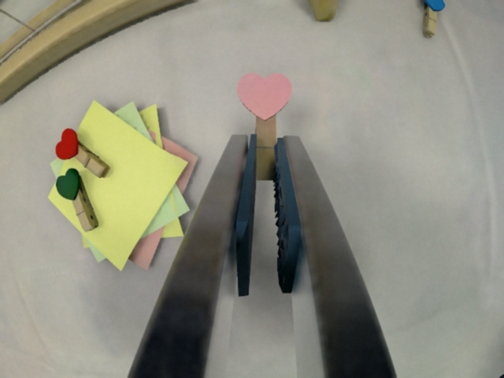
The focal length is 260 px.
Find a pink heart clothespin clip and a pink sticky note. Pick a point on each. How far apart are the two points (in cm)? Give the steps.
Pink heart clothespin clip: pixel (275, 93), depth: about 8.6 cm
Pink sticky note: pixel (145, 252), depth: about 14.8 cm
Gap across the image: about 10.3 cm
Depth gap = 14.8 - 8.6 = 6.2 cm
Total distance = sqrt(gap across the image^2 + depth gap^2) = sqrt(10.3^2 + 6.2^2) = 12.0 cm
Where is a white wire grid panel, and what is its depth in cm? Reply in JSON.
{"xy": [65, 11], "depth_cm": 12.0}
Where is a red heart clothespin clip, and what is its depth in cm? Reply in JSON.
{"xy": [71, 148], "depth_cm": 12.9}
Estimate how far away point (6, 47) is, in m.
0.127
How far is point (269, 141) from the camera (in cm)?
8.9
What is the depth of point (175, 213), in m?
0.143
